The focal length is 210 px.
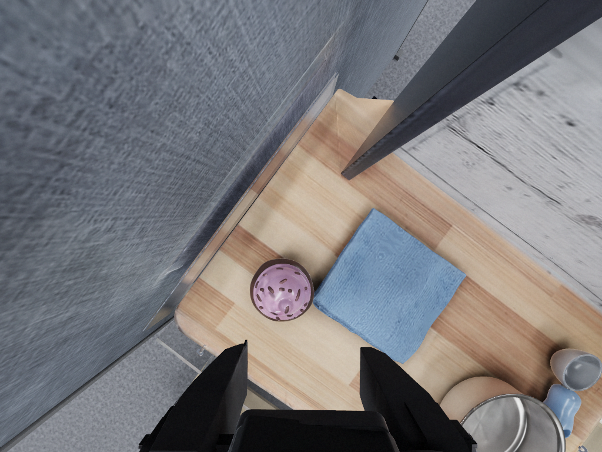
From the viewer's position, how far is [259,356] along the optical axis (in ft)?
0.65

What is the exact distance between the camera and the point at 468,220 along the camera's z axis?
20.1 centimetres

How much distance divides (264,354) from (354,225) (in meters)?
0.15

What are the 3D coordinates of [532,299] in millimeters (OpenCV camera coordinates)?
(224, 71, 203)

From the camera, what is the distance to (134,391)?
792 millimetres

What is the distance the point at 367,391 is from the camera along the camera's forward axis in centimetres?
8.8

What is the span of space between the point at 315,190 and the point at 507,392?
0.24 meters

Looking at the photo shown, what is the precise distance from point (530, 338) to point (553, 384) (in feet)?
0.14

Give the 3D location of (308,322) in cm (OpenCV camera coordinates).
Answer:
(0.7, 9.1, 19.9)

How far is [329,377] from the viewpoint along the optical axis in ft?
0.66

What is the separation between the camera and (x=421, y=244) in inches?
7.52

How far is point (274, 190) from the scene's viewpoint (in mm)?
196

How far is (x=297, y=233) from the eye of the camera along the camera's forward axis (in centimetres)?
19.7

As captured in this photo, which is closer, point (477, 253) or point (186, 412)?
point (186, 412)

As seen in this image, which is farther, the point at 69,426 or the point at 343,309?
the point at 69,426

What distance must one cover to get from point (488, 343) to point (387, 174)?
19.0 centimetres

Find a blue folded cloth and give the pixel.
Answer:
[417, 281]
